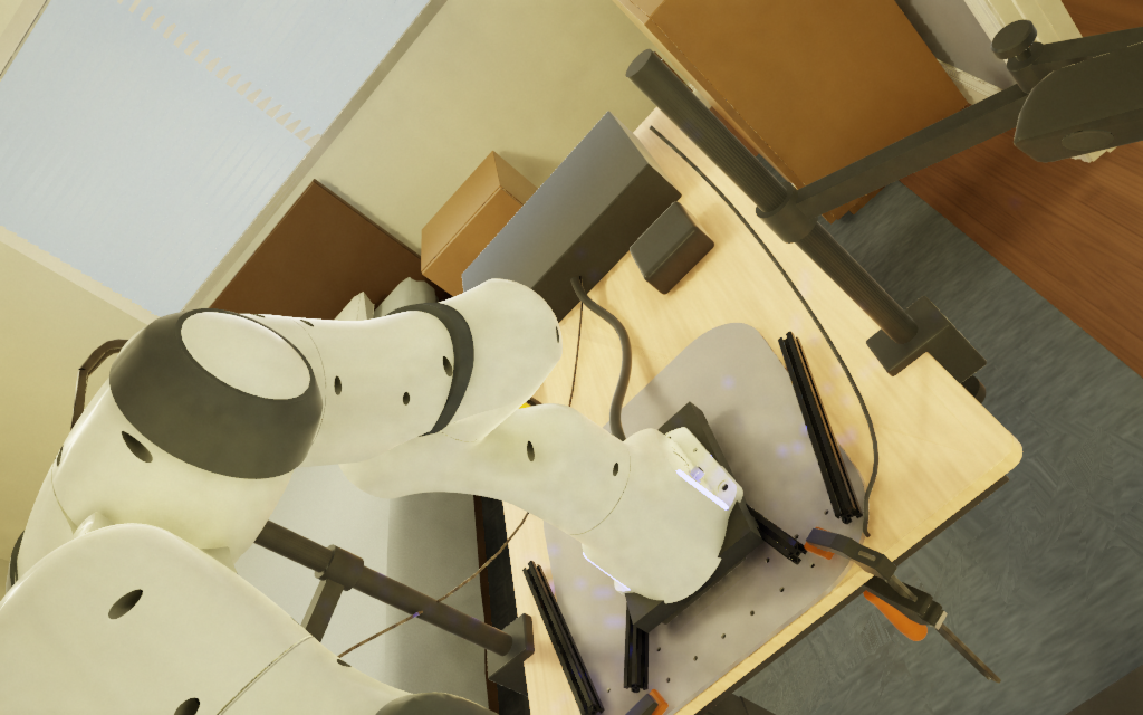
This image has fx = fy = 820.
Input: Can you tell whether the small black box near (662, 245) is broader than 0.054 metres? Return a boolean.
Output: true
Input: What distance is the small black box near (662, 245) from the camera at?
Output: 1.29 metres
